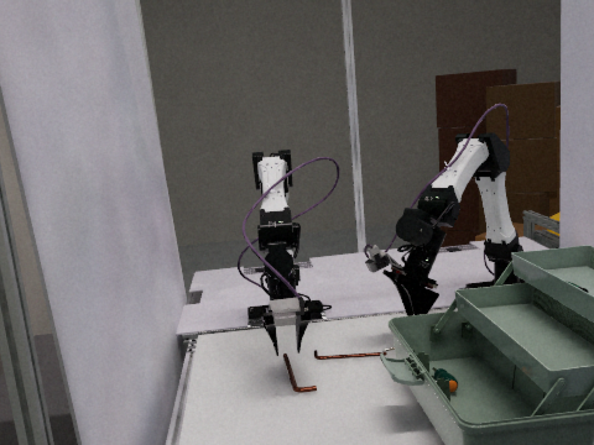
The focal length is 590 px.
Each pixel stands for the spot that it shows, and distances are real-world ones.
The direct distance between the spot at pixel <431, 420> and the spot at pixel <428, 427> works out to 1.1 cm.
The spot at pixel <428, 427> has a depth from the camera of 103.6 cm.
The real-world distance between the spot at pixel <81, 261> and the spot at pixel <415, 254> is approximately 73.9 cm.
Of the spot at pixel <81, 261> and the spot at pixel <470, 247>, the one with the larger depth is the spot at pixel <470, 247>.
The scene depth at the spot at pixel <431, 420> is 103.8 cm.
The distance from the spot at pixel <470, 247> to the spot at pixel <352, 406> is 115.0 cm.
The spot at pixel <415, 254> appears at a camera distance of 131.0 cm.
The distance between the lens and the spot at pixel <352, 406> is 112.3 cm.
